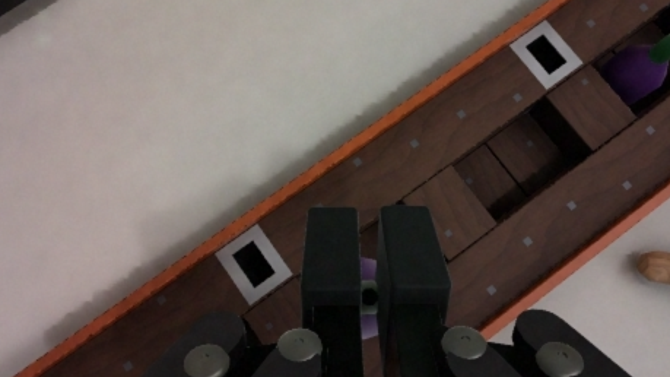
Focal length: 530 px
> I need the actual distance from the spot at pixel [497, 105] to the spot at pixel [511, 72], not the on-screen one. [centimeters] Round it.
1 centimetre
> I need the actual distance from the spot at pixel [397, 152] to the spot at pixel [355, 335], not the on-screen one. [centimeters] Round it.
9 centimetres
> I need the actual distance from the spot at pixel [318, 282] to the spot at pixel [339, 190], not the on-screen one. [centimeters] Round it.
8 centimetres
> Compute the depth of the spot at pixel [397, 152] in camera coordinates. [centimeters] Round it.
15 centimetres
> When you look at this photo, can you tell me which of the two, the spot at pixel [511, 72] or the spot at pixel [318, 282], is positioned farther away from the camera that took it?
the spot at pixel [511, 72]
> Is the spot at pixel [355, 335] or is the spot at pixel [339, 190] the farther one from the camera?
the spot at pixel [339, 190]
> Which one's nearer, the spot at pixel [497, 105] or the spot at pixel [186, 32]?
the spot at pixel [497, 105]
